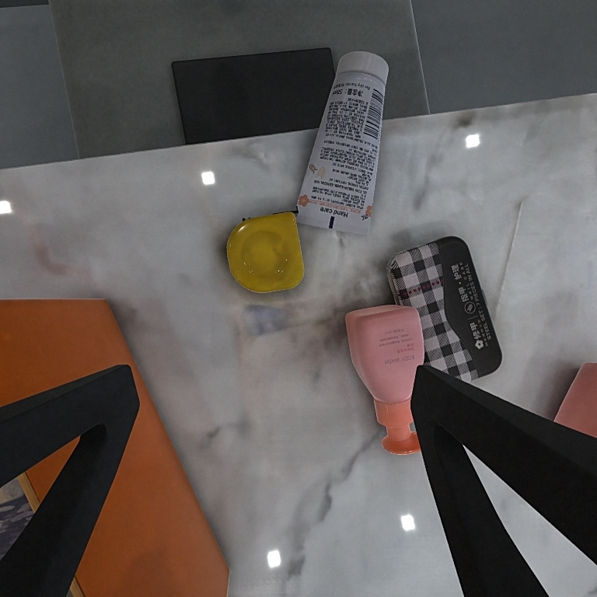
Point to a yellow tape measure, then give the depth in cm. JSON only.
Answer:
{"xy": [265, 260], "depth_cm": 20.7}

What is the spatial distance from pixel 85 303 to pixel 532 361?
31.0 cm

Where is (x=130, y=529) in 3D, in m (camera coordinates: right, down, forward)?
(-0.074, 0.102, 0.144)

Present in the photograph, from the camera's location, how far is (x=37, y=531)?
61 millimetres

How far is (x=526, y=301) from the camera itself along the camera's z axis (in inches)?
9.83

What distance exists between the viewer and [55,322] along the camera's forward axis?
0.152 metres

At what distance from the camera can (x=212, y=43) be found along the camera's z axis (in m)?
0.401

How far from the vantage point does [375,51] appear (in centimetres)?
42.5

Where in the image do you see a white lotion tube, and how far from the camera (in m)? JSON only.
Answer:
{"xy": [333, 205], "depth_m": 0.225}

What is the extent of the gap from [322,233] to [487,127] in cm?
15.0

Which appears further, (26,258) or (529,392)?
(529,392)

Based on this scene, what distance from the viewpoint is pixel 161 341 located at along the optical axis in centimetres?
21.9

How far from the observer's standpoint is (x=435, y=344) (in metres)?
0.219

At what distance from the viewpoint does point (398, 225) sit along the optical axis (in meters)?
0.238

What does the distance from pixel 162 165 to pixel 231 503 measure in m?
0.234

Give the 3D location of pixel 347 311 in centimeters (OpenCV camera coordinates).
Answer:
(3.5, 0.9, 23.3)

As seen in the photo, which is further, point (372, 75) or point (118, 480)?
point (372, 75)

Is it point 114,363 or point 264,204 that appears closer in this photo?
point 114,363

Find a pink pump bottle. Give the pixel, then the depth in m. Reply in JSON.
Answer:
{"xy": [394, 358], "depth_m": 0.197}

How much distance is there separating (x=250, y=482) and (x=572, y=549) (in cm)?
25.8
